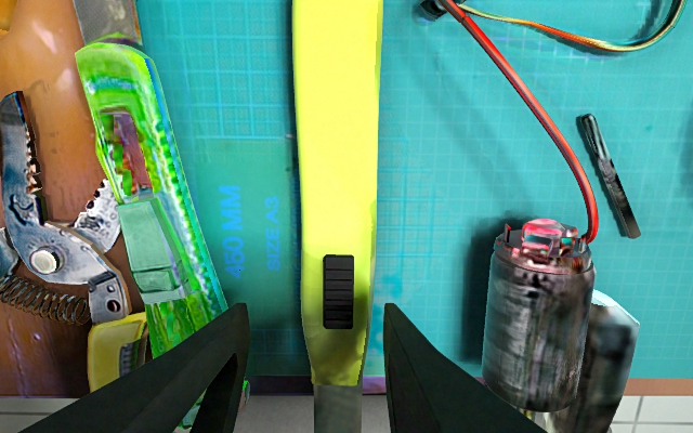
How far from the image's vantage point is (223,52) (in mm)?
123

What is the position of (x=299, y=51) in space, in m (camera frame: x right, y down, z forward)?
(-0.013, -0.046, 0.110)

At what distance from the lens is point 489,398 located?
6.5cm

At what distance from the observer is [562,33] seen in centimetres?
11.9

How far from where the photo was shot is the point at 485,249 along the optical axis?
13.9 centimetres

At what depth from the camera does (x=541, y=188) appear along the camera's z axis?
0.13m

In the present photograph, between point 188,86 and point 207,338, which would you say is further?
point 188,86

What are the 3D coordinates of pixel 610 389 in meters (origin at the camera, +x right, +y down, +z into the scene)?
(0.082, 0.054, 0.124)

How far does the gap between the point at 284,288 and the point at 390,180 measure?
0.05m

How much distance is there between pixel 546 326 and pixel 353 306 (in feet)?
0.19

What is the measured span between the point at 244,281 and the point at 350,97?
75 millimetres

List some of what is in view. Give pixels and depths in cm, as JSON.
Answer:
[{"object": "yellow-handled wire stripper", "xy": [65, 250], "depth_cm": 13.2}, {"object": "yellow utility knife", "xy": [349, 178], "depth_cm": 12.0}, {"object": "dark slim rod", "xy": [590, 123], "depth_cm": 12.4}, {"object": "large green utility knife", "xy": [136, 117], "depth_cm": 11.4}, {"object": "grey electric motor", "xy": [559, 343], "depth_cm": 11.4}]

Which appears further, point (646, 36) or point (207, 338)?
point (646, 36)

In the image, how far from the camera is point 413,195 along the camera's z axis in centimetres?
13.4

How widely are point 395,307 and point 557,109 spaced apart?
8.2 centimetres

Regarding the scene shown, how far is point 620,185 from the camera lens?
0.13m

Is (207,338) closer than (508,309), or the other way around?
(207,338)

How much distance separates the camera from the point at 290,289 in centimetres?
14.3
